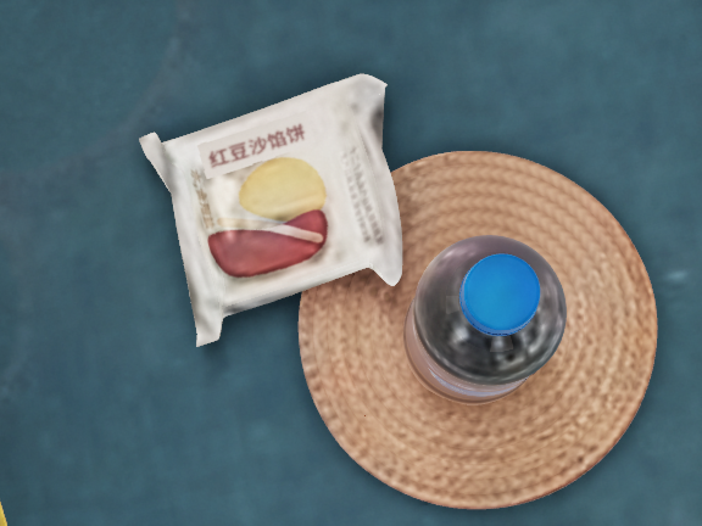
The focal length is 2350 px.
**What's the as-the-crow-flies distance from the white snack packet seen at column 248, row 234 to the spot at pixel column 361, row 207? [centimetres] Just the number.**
5.0

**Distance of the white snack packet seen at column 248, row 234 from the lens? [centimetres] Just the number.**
100.7

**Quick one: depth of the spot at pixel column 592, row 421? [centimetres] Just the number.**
102.2

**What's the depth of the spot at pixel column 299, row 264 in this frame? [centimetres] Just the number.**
100.8

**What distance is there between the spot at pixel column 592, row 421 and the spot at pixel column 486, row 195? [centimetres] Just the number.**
11.0

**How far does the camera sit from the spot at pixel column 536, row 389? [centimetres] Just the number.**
102.3

